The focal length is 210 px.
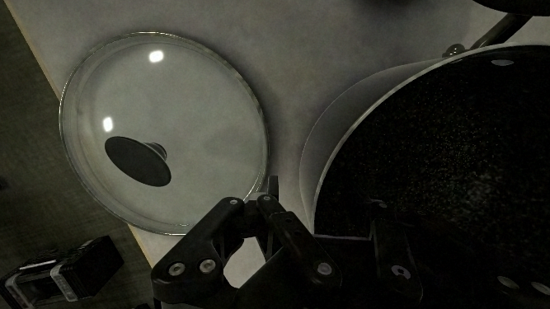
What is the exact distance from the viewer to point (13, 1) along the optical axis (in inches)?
8.15

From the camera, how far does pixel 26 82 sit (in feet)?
2.140

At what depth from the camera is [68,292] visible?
685mm

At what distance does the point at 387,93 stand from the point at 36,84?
0.996m

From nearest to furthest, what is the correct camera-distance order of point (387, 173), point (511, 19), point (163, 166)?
point (511, 19), point (163, 166), point (387, 173)

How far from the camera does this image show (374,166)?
25.0 cm

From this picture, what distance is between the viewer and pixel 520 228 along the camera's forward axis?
207 mm

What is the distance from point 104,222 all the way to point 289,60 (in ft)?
3.153

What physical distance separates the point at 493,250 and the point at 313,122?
0.575 feet

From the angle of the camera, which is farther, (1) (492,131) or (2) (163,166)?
(1) (492,131)

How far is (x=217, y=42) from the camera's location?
216mm

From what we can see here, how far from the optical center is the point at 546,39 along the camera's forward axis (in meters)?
0.213

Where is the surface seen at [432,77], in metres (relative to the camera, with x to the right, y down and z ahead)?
(0.160, -0.078, 0.215)

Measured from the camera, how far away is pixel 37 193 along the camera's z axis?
2.508ft

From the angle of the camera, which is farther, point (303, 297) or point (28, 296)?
point (28, 296)

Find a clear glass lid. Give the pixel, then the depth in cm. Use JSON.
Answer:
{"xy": [152, 89], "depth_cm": 20.0}

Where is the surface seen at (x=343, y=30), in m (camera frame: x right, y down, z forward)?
(0.069, -0.125, 0.212)

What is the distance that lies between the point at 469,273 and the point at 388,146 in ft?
0.534
